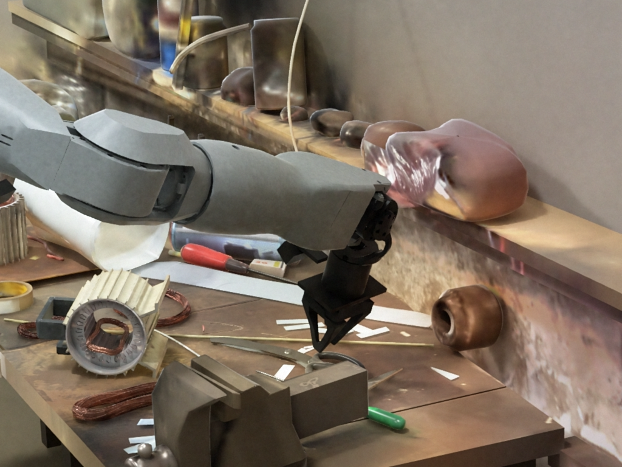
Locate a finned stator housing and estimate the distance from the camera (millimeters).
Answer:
(113, 359), 2407 millimeters

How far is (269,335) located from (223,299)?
17.4 centimetres

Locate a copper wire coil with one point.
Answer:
(109, 411)

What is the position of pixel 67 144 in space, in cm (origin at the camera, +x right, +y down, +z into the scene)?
(-25.3, -9.2, 187.1)

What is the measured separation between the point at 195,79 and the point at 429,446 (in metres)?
1.02

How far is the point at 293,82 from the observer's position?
278.7 cm

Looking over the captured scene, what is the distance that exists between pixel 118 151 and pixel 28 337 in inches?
28.67

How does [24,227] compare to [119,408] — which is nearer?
[119,408]

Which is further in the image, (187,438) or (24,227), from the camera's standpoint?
(24,227)

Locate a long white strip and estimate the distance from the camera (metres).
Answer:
[181,273], 2.780 metres

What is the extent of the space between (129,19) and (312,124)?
0.65 metres

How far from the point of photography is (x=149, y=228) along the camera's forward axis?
286.9 centimetres

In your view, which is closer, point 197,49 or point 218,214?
point 218,214

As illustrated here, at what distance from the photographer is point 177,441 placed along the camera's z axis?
1.99 m

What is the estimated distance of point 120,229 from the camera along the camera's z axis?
2.91 meters

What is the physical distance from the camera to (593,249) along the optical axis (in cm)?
212.5

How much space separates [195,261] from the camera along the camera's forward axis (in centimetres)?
281.4

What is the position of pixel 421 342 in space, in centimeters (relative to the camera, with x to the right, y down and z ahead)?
(15.3, 15.0, 248.8)

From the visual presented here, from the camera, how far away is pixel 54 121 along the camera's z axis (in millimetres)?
1878

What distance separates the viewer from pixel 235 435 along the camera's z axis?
6.661 feet
